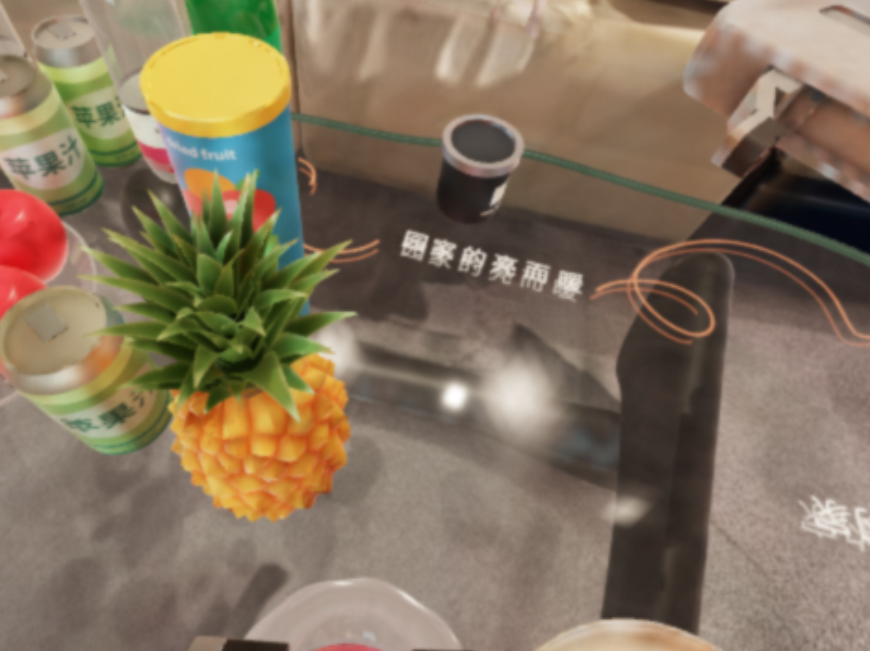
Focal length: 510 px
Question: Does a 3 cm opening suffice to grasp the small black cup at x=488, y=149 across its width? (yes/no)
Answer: No

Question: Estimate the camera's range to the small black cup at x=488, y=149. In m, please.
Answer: Approx. 0.429 m

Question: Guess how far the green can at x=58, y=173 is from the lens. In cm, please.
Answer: Approx. 41.6 cm

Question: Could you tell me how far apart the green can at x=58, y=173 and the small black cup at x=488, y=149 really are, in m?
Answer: Approx. 0.356 m

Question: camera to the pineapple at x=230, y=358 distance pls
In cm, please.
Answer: Approx. 20.3 cm

